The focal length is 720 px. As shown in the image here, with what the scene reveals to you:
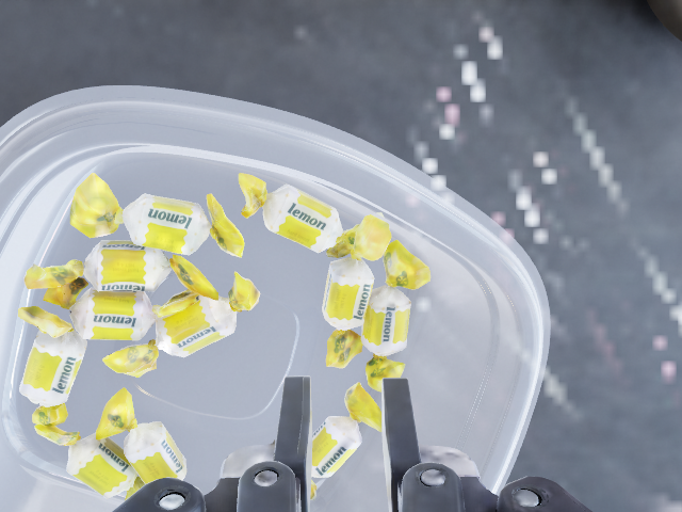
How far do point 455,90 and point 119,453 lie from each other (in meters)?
0.168

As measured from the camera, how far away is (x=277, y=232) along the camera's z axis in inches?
8.85

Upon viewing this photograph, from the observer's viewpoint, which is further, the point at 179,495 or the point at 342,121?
the point at 342,121

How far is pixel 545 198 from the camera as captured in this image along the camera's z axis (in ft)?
0.837

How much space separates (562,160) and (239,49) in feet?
0.385

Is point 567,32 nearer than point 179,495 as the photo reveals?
No

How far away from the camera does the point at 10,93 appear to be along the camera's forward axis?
210 mm

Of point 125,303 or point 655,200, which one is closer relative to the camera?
point 125,303

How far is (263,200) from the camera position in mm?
225

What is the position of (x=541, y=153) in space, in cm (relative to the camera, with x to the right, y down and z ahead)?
(7.0, -3.6, 24.9)

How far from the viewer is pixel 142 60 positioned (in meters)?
0.213

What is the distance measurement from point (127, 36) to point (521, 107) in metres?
0.128

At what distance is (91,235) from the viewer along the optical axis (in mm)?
216

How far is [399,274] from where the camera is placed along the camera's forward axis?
0.791ft

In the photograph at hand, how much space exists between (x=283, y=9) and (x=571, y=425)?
19.9cm

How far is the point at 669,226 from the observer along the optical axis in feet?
0.884

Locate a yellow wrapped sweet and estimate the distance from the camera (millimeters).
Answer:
[289,211], 222 millimeters

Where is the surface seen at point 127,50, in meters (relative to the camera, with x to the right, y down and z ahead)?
(-0.063, -0.061, 0.212)
